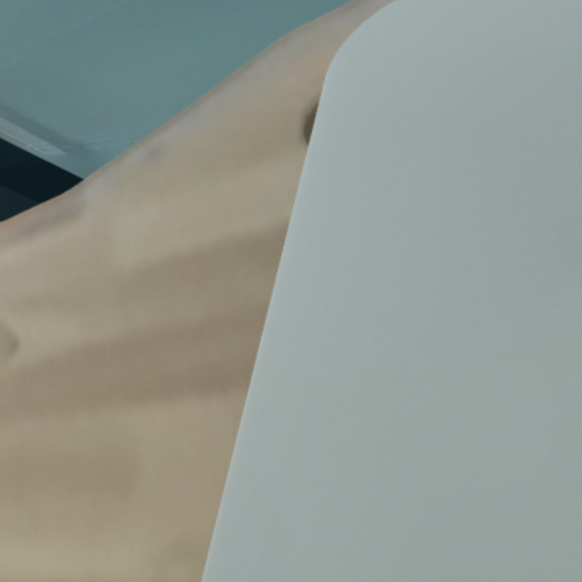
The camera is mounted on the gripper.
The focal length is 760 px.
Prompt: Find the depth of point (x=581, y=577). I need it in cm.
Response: 10.4 cm

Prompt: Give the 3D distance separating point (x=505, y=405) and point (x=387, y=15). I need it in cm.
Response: 12.2 cm

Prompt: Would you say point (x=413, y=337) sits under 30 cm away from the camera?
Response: yes

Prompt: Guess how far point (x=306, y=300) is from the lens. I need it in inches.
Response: 6.4 in

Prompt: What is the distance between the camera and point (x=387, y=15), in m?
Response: 0.200 m

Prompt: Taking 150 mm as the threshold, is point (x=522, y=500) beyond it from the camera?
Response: no

